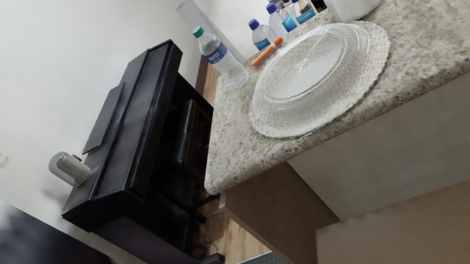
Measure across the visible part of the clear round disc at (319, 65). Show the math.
Real size ≈ 32.7 cm
Endpoints: (255, 114), (366, 31)
Apparent size = √((366 - 255)² + (114 - 31)²) = 139 px
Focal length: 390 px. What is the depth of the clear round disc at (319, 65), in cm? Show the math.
Depth = focal length · real size / apparent size = 390 · 32.7 / 139 = 91.7 cm
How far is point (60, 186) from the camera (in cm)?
197.4
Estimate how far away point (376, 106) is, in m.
0.765
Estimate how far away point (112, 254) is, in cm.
207.7
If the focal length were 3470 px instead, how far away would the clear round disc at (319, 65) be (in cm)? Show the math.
Depth = focal length · real size / apparent size = 3470 · 32.7 / 139 = 816.3 cm
